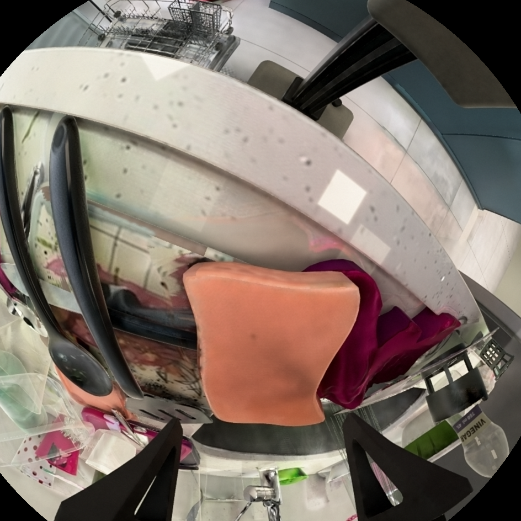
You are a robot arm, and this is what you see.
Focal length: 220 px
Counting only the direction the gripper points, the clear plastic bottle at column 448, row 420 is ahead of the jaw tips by 5.1cm.
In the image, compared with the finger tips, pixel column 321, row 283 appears higher.
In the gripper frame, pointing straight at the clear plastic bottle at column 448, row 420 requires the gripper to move down.
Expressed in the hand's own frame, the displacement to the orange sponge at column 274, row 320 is 0.4cm right, 5.1cm up and 2.8cm forward.
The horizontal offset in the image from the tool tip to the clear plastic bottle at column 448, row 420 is 35.2cm right.
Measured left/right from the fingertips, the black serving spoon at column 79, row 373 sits 17.4cm left.
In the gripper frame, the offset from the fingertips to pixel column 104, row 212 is 9.0cm left, 10.7cm up and 4.3cm forward.
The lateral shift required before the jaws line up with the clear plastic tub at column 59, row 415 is 21.4cm left.
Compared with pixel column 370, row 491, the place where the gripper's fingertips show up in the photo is higher.
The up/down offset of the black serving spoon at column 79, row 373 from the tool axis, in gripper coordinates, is 3.5cm down.
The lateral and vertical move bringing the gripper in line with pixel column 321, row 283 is 2.5cm right and 7.0cm up.
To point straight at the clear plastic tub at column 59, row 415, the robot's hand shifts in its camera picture down.
